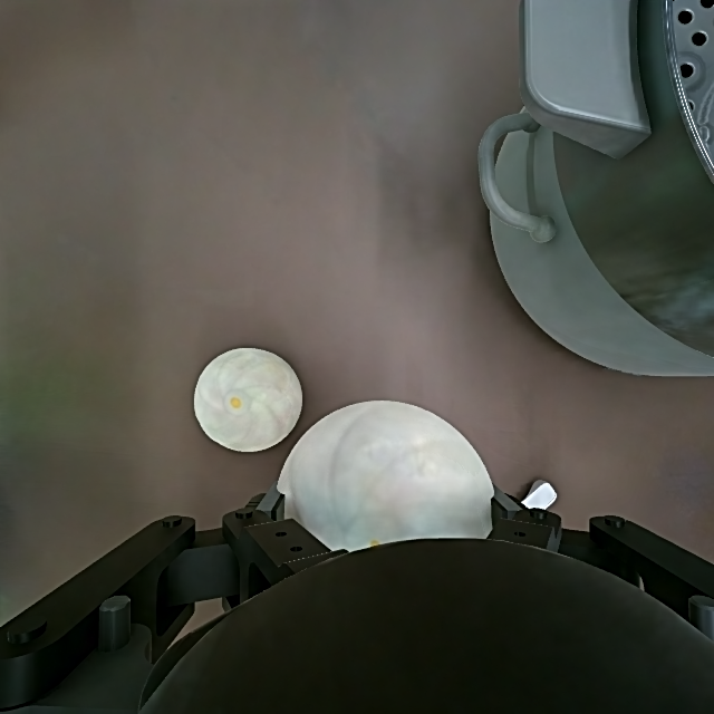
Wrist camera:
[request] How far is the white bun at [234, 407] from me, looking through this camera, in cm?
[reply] It's roughly 30.4 cm from the lens.
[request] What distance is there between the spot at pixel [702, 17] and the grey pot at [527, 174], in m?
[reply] They're about 0.106 m apart.
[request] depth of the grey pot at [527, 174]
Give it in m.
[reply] The camera is 0.250 m from the grey pot at [527, 174].
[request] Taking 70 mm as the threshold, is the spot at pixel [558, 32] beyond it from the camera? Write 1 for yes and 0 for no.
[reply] 1
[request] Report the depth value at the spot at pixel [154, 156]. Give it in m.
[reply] The spot at pixel [154, 156] sits about 0.356 m away.
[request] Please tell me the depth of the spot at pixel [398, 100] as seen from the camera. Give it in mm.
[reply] 352 mm or so.
